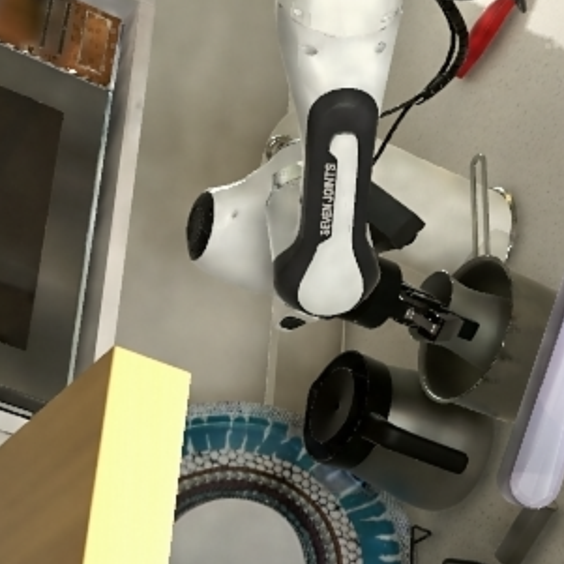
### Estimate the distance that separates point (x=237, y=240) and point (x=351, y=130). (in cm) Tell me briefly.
Best guess: 23 centimeters.

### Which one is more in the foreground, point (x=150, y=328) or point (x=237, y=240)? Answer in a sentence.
That's point (x=237, y=240).

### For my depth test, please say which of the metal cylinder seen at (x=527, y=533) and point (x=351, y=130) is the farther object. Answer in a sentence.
It's the metal cylinder seen at (x=527, y=533).

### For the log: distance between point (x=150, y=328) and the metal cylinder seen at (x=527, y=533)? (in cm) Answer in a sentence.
It comes to 63 centimeters.

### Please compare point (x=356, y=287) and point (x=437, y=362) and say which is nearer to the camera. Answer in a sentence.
The nearer one is point (x=356, y=287).

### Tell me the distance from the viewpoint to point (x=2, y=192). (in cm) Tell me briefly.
186 centimeters or so.

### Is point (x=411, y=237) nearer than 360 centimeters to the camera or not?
Yes.

